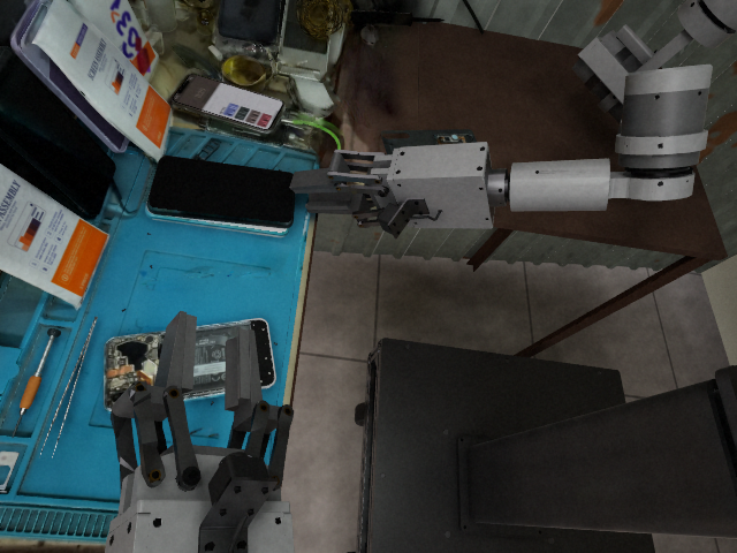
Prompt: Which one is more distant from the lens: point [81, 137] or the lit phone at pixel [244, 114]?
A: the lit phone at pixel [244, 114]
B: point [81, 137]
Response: A

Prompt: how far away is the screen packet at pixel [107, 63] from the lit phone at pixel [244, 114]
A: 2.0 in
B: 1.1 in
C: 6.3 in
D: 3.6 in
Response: C

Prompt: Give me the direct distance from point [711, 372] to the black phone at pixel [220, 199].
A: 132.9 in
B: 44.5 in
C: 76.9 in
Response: C

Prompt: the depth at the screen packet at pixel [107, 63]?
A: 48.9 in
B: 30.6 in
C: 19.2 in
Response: C

